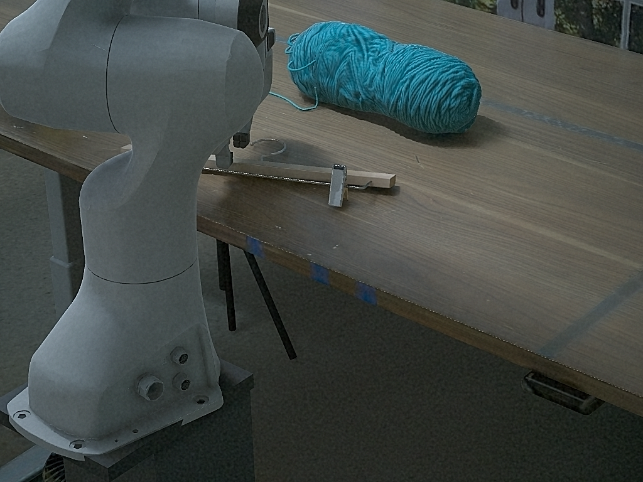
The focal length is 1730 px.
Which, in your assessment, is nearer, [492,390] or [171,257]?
[171,257]

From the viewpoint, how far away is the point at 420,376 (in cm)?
333.1

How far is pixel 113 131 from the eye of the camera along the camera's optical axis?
1595 mm

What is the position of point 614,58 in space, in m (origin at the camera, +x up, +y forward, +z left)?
(0.260, 2.467, -0.417)

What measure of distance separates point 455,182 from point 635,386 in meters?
0.481

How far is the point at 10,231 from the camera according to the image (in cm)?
388.5

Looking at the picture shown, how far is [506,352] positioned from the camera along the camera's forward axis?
1.829m

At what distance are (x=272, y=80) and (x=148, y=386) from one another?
0.869 metres

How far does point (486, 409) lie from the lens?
3228mm

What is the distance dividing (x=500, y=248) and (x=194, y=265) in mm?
452

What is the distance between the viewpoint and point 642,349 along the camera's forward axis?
1.800m

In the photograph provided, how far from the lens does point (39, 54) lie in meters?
1.563

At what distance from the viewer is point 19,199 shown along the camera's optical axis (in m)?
4.017

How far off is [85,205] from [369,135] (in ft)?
2.292

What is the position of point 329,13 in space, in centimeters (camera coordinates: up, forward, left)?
(34.8, 264.6, -1.2)

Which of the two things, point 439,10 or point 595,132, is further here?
point 439,10

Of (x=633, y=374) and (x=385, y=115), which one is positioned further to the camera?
(x=385, y=115)
